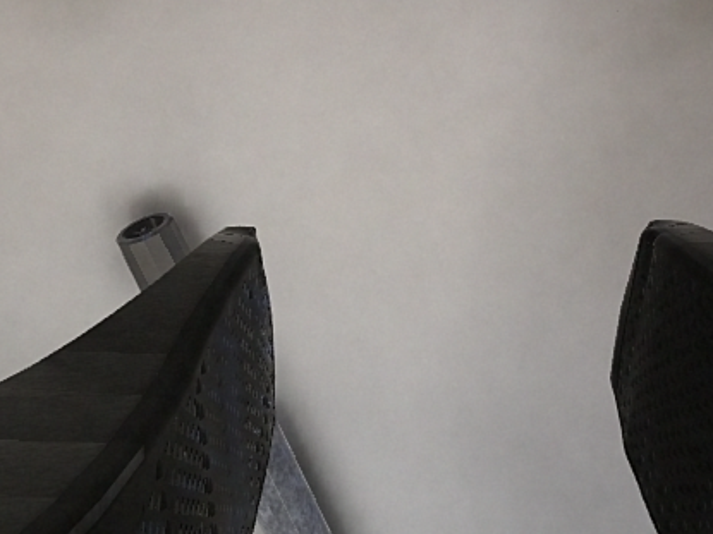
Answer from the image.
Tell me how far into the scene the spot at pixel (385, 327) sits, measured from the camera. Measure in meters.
Depth: 0.19 meters.
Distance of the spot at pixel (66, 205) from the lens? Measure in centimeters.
Looks like 18 centimeters.
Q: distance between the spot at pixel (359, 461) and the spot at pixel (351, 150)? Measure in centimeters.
My estimate is 8 centimeters.
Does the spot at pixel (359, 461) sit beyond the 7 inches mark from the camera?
yep
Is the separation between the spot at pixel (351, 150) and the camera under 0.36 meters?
yep
